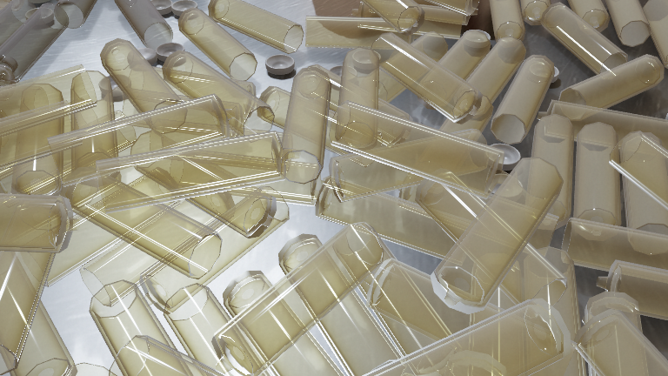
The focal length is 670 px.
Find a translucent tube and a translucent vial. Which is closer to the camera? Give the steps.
Translucent tube: pixel (422, 70), depth: about 24.4 cm
Translucent vial: pixel (39, 222), depth: about 16.0 cm
Compare the depths: 16.0 < 24.4
Closer: translucent vial
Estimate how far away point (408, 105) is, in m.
0.277
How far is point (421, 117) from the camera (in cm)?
27.0
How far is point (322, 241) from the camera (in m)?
0.216
